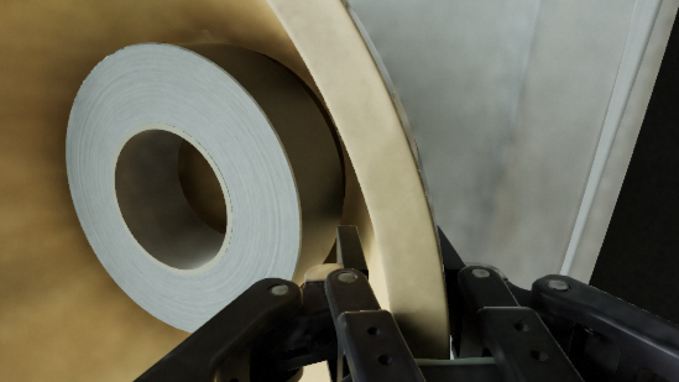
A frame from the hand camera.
Question: what depth is pixel (318, 194) at
Use millimeters.
Answer: 211mm

Question: camera distance: pixel (74, 284) less than the plastic storage box near (640, 21)?
Answer: No

Question: How far off is pixel (306, 182) from whoever took this picture? Use millimeters.
Answer: 200mm

Question: How far away does pixel (464, 335) sit from the point where this was shot? Use millimeters.
Answer: 117mm

Question: Identify the one closer to the camera: pixel (520, 113) or pixel (46, 288).
Answer: Pixel (520, 113)

